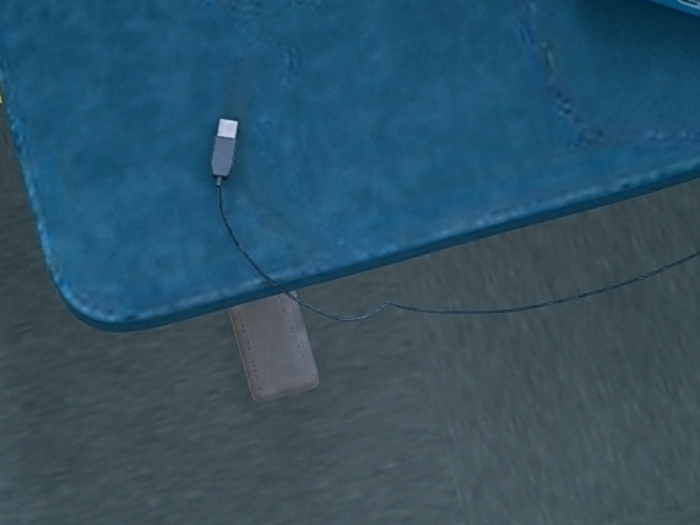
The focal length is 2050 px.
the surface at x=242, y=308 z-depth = 2.1 m.
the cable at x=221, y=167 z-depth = 1.3 m.
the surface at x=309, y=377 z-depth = 2.1 m.
